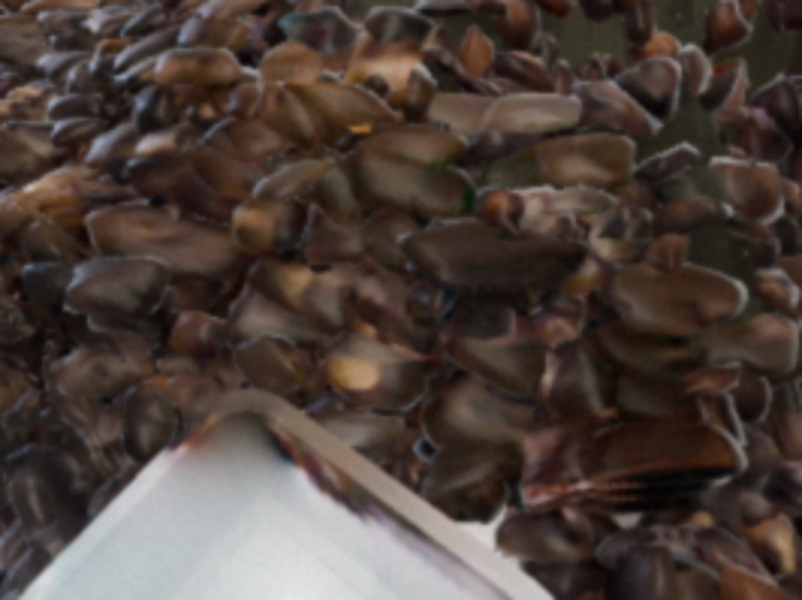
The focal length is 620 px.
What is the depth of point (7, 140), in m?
0.360
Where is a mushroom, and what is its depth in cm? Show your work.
Location: (327, 215)
Edges: (255, 249), (352, 193)
Apparent span = √((352 − 255)² + (249 − 193)²) = 112 px
Physical span ≈ 6.1 cm
Depth = focal length × physical span ÷ apparent span = 620 × 6.1 ÷ 112 = 33.8 cm
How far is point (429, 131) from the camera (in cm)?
34.8
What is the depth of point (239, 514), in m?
0.216
